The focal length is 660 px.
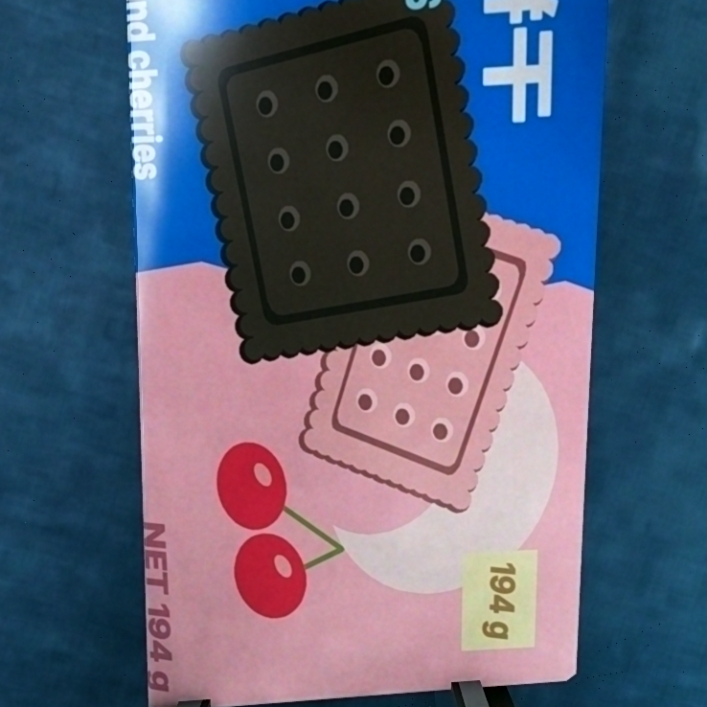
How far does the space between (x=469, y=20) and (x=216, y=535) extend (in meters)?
0.12

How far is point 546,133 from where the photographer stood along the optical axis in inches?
5.29

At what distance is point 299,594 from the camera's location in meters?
0.14

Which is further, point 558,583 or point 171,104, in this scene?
point 558,583

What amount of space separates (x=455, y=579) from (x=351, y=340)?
58 millimetres

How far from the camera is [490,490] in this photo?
0.14m

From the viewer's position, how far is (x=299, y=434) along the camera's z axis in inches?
5.38

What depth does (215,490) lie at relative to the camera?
0.447ft

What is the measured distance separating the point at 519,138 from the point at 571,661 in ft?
0.38

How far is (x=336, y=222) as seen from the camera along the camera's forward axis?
0.13m

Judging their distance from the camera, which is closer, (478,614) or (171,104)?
(171,104)

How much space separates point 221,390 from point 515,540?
72mm

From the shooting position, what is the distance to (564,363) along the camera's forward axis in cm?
14.1

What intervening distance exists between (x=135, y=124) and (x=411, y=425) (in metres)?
0.08

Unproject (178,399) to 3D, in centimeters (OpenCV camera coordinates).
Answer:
(-3.5, 0.9, 13.3)

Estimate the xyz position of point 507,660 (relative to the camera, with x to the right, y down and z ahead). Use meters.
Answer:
(0.035, 0.070, 0.149)

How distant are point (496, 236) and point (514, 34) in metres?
0.04

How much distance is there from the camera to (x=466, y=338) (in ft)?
0.45

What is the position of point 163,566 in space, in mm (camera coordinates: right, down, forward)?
(-40, 44, 137)

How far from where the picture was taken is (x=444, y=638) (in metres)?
0.15
